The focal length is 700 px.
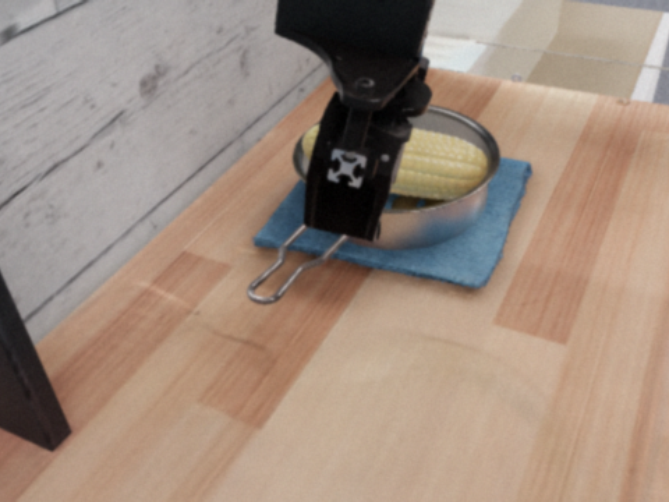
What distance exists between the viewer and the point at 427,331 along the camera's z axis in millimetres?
292

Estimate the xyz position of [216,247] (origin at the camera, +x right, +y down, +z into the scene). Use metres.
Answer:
(-0.058, -0.002, 0.343)

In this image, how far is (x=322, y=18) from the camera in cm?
21.6

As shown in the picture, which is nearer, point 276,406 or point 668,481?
point 668,481

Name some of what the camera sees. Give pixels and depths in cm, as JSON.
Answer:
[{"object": "blue napkin", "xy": [480, 258], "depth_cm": 31.6}]

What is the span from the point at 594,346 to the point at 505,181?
0.362ft

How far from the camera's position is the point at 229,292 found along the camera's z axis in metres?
0.318

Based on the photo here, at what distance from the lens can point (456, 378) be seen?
27.2 centimetres

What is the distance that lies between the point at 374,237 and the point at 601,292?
12.4cm

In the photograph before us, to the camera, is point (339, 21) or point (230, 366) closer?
point (339, 21)

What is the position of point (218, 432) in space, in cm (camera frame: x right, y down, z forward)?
(-4.3, 6.7, 25.9)

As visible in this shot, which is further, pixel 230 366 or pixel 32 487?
pixel 230 366

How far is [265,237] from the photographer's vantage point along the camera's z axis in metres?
0.337

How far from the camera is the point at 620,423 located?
252 millimetres

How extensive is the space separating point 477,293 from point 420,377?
55 mm

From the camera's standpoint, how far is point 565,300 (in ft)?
0.989

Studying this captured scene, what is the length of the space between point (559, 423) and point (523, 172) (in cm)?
15.4

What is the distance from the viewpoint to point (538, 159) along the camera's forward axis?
15.24 inches
